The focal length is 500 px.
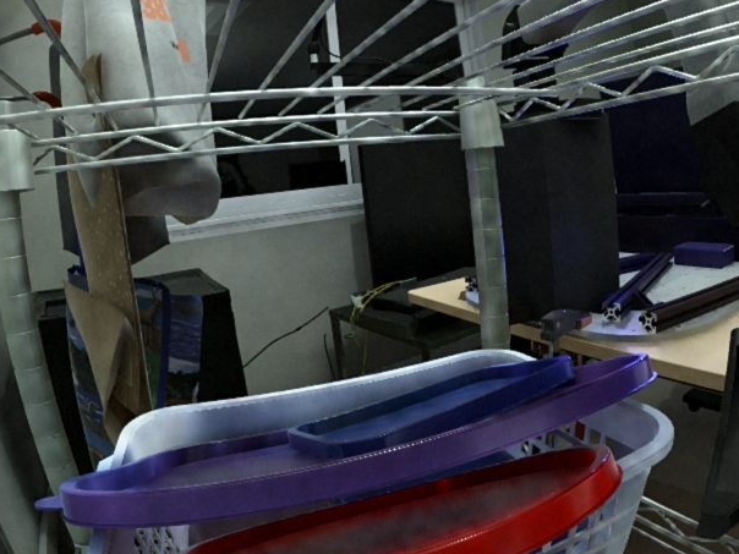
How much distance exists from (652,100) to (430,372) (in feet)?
2.71

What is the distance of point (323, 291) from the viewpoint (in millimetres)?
2102

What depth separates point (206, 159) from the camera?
370 millimetres

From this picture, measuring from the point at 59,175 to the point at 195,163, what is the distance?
1.616 ft

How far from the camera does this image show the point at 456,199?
2.09 m

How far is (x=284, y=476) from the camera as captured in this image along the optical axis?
0.15m

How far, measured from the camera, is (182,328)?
0.66 meters

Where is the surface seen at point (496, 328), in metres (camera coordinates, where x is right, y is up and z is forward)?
(0.108, -0.046, 0.419)

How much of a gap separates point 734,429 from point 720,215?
792 millimetres

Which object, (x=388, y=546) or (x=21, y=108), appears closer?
(x=388, y=546)

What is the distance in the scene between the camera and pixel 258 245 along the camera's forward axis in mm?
1928

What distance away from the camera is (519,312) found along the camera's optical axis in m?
0.63

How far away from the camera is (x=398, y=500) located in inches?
11.32

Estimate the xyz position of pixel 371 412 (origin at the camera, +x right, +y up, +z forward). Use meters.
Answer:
(0.001, -0.091, 0.327)

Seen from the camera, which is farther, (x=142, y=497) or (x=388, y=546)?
(x=388, y=546)

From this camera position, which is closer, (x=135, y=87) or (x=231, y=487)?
(x=231, y=487)

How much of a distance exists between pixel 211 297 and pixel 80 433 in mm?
496
